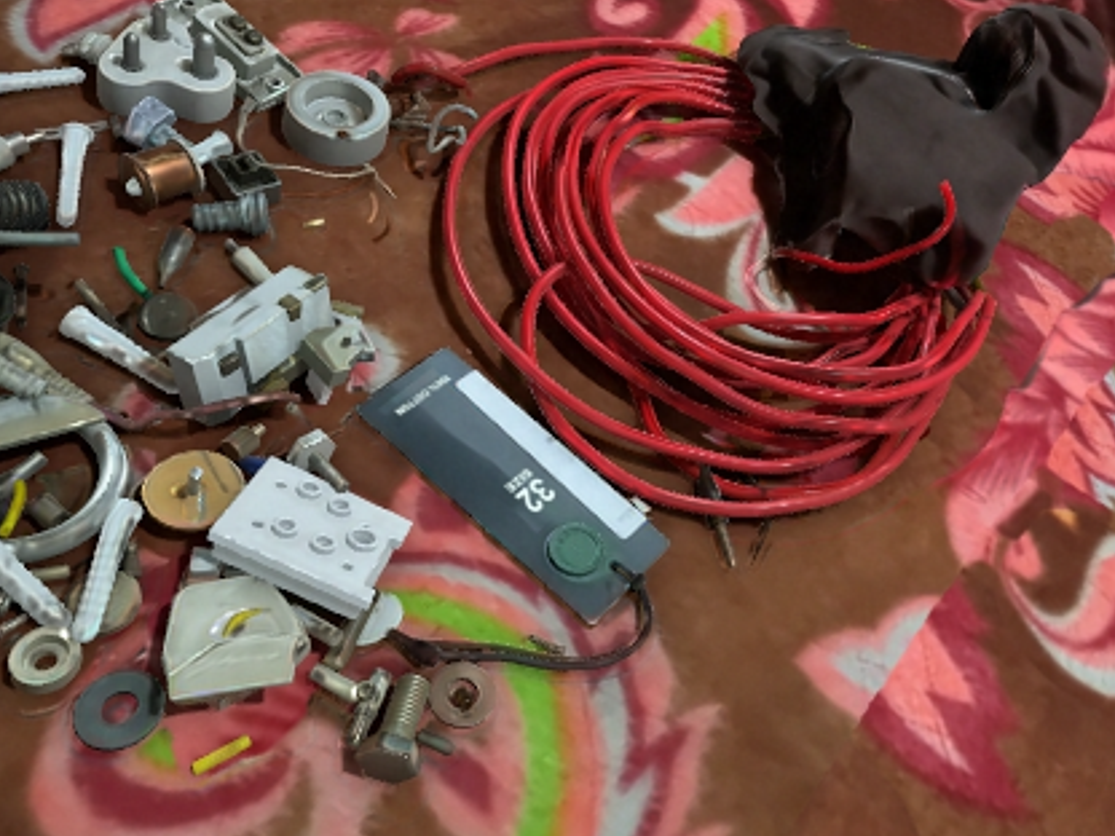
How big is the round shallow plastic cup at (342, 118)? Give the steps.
Real size ~ 3.8 cm
Edge pixels: (284, 112), (388, 124)
Size in the image = sqrt((388 - 284)**2 + (124 - 112)**2) = 105 px
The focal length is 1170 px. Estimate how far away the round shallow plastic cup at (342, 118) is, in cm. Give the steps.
Distance from the camera = focal length * real size / size in the image = 1170 * 3.8 / 105 = 42.3 cm
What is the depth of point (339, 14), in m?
0.517
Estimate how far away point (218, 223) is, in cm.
41.2
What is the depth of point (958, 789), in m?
0.380
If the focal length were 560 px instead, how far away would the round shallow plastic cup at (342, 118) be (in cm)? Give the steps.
Distance from the camera = focal length * real size / size in the image = 560 * 3.8 / 105 = 20.3 cm
